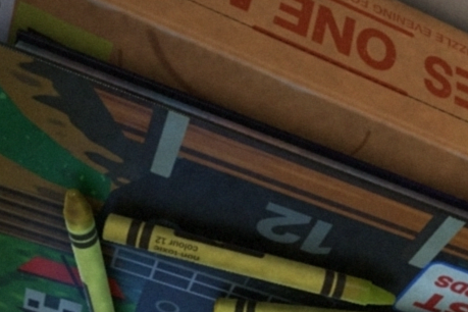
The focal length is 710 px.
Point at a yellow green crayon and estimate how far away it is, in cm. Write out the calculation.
Position in the image: (335, 287)
Edge pixels: (104, 225), (395, 299)
Size in the image = √((395 - 104)² + (299 - 225)²) = 300 px
True size ≈ 9.1 cm
Depth = focal length · true size / size in the image = 710 · 9.1 / 300 = 21.5 cm
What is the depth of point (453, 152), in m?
0.192
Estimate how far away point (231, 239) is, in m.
0.217
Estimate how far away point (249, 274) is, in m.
0.217
